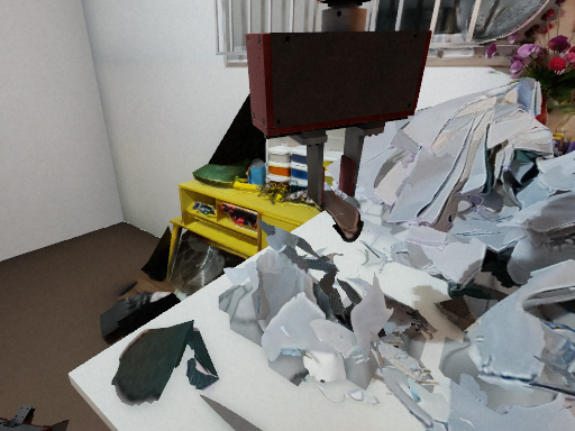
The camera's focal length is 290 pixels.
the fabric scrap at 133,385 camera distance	302 mm.
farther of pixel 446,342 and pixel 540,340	Pixel 446,342.
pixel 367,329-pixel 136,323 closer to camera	Pixel 367,329.
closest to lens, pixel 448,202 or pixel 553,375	Pixel 553,375.
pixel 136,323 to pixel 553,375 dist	1486 mm.
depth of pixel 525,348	292 mm.
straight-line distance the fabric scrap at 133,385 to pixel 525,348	397 mm.
